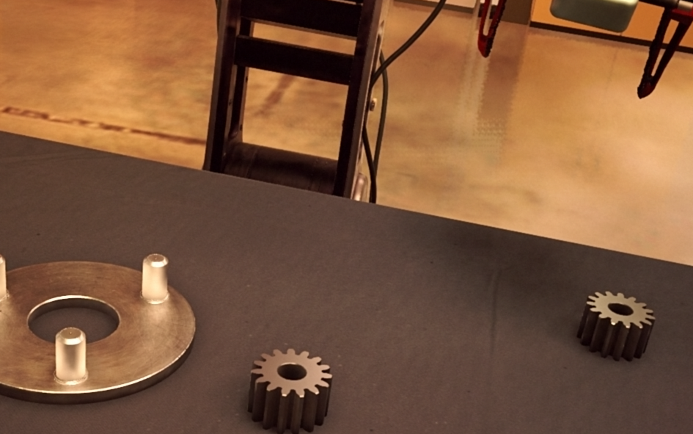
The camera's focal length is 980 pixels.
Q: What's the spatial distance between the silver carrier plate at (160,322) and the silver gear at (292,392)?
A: Close to 11.0 centimeters.
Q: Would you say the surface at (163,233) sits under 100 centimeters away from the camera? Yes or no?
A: yes
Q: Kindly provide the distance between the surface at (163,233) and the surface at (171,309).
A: My estimate is 11.3 centimeters.
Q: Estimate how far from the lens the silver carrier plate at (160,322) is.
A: Around 56.0 centimeters.
